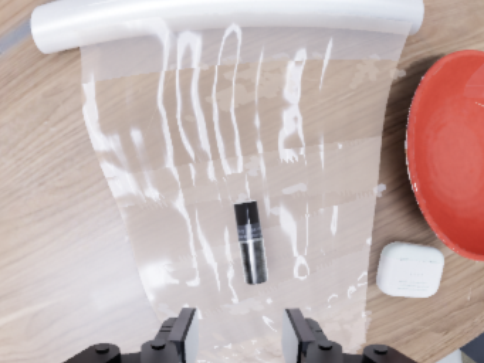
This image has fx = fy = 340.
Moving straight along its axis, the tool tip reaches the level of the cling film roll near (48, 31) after 3.2 in.
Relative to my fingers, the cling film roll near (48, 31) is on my left.
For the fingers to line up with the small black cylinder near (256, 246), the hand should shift 0.5 in right.
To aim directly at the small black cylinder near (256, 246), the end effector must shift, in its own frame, up.
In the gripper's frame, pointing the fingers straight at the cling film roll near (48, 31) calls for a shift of 5.7 in left and 7.4 in up.
